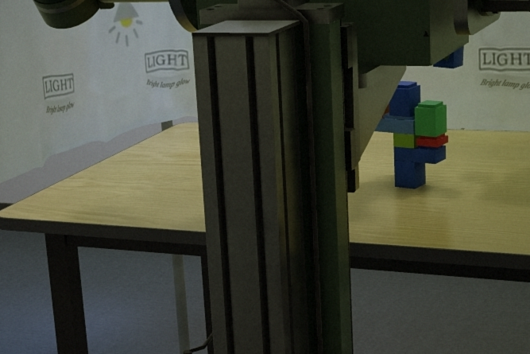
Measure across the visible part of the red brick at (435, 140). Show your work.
Real span ≈ 4.4 cm
Endpoints: (416, 143), (448, 139)
Apparent span = √((448 − 416)² + (143 − 139)²) = 32 px
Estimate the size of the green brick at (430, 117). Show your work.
Real span ≈ 5.1 cm
Endpoints: (430, 100), (430, 136)
Apparent span = 136 − 100 = 36 px
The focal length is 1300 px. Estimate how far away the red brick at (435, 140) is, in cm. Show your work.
Distance = focal length × real span / apparent span = 1300 × 4.4 / 32 = 178.8 cm
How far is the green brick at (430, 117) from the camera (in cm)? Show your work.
Distance = focal length × real span / apparent span = 1300 × 5.1 / 36 = 184.2 cm
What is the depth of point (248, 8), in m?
1.302
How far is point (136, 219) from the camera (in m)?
1.751
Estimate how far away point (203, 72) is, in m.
1.249
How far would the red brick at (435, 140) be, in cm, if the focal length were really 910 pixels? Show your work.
Distance = focal length × real span / apparent span = 910 × 4.4 / 32 = 125.1 cm
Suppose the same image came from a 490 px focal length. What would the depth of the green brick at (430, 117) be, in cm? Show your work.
Distance = focal length × real span / apparent span = 490 × 5.1 / 36 = 69.4 cm
